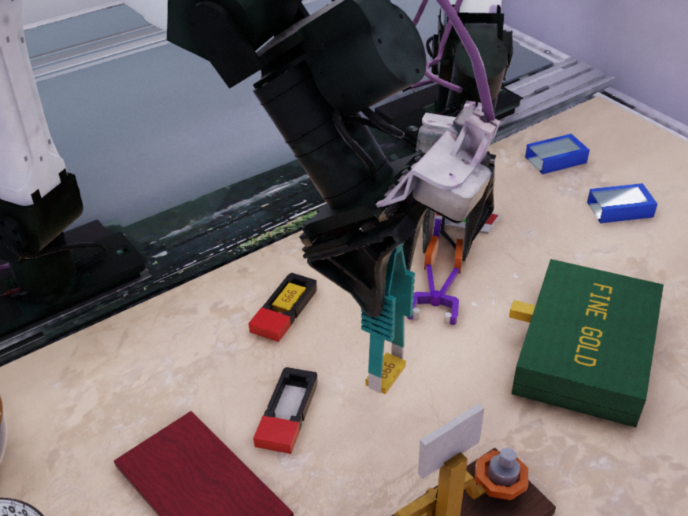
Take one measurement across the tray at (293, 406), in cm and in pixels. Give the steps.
Physical span ≈ 3.8 cm
Edge pixels: (268, 403), (305, 417)
Apparent span = √((305 - 268)² + (417 - 403)²) = 40 px
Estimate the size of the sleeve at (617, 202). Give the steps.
Physical span ≈ 8.0 cm
Edge pixels: (589, 206), (654, 199)
Apparent span = √((654 - 589)² + (206 - 199)²) = 65 px
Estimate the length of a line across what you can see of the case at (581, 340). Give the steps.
Physical span ≈ 12.4 cm
Edge pixels: (528, 328), (652, 356)
Apparent span = √((652 - 528)² + (356 - 328)²) = 127 px
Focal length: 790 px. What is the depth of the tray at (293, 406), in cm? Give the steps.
Depth = focal length · physical span / apparent span = 790 · 3.8 / 40 = 75.0 cm
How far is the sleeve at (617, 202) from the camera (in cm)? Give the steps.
Depth = focal length · physical span / apparent span = 790 · 8.0 / 65 = 97.2 cm
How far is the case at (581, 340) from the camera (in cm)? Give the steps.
Depth = focal length · physical span / apparent span = 790 · 12.4 / 127 = 77.1 cm
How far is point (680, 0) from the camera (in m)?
1.134
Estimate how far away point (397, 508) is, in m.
0.701
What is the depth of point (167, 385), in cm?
80.0
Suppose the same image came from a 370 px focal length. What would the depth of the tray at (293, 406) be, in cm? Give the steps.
Depth = focal length · physical span / apparent span = 370 · 3.8 / 40 = 35.1 cm
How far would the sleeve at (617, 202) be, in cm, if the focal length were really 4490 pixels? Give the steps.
Depth = focal length · physical span / apparent span = 4490 · 8.0 / 65 = 552.6 cm
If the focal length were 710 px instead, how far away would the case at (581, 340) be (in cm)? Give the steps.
Depth = focal length · physical span / apparent span = 710 · 12.4 / 127 = 69.3 cm
